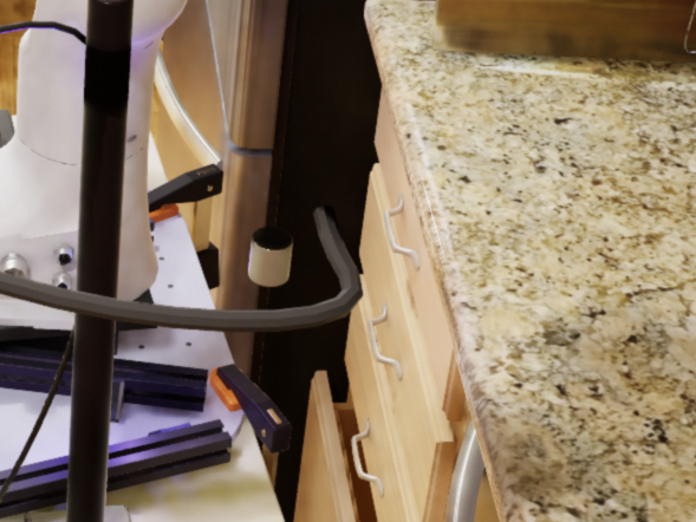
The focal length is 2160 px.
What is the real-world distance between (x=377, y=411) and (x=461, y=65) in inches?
16.10

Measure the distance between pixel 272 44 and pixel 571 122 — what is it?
0.394 metres

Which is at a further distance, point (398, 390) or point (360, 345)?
point (360, 345)

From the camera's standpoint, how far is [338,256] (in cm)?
119.7

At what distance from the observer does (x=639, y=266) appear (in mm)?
1996

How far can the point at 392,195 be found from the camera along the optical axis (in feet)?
7.622

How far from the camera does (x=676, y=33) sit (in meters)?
2.283

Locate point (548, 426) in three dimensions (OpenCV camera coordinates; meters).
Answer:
(0.167, 0.138, 1.796)

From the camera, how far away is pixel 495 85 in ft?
7.308

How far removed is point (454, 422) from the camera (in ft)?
6.910

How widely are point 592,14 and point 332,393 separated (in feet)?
2.259

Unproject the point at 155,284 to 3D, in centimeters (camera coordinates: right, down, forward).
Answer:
(-17.5, 2.1, 196.3)

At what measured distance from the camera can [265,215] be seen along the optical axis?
254.7cm

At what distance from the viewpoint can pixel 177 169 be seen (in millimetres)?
3155

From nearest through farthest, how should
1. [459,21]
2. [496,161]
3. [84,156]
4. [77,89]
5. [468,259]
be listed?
[84,156]
[77,89]
[468,259]
[496,161]
[459,21]

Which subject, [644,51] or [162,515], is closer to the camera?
[162,515]

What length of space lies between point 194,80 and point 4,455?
4.034ft
